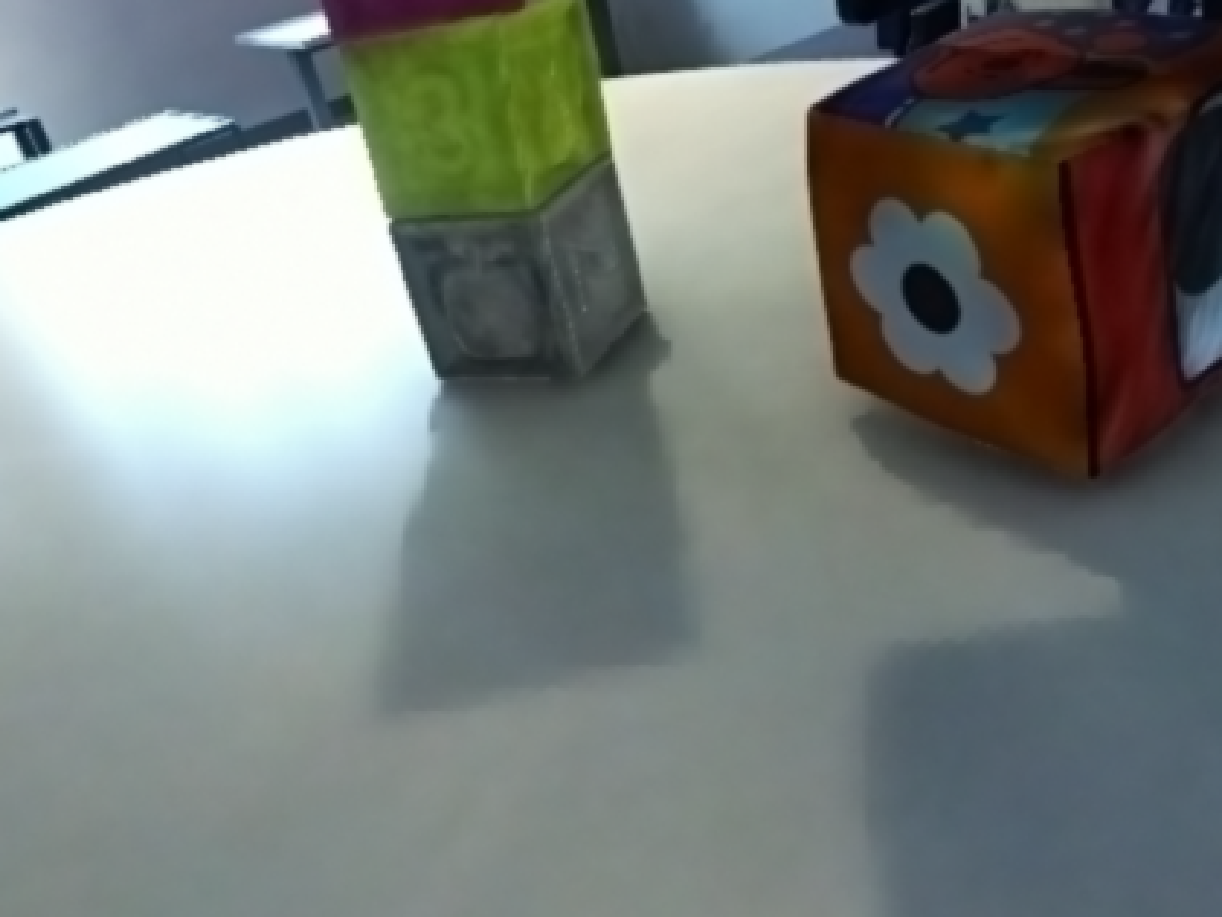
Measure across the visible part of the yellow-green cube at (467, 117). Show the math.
True size ≈ 7.5 cm
Edges: (365, 145), (600, 81)
Size in pixels = √((600 − 365)² + (145 − 81)²) = 244 px
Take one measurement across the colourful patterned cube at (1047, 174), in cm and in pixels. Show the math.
True size ≈ 11.0 cm
Edges: (1029, 457), (1059, 9)
Size in pixels = √((1059 − 1029)² + (457 − 9)²) = 449 px
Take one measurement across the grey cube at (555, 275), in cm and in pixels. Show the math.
True size ≈ 7.6 cm
Edges: (418, 319), (635, 250)
Size in pixels = √((635 − 418)² + (319 − 250)²) = 228 px
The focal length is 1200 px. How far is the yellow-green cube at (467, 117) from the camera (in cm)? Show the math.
Distance from the camera = focal length × true size / size in pixels = 1200 × 7.5 / 244 = 36.9 cm
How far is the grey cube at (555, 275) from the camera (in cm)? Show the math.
Distance from the camera = focal length × true size / size in pixels = 1200 × 7.6 / 228 = 40.0 cm
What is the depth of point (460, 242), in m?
0.366
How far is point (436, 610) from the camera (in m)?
0.280
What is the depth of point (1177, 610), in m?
0.227
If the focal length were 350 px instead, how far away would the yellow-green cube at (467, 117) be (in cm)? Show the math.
Distance from the camera = focal length × true size / size in pixels = 350 × 7.5 / 244 = 10.8 cm
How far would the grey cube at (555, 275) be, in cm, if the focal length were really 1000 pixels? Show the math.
Distance from the camera = focal length × true size / size in pixels = 1000 × 7.6 / 228 = 33.3 cm
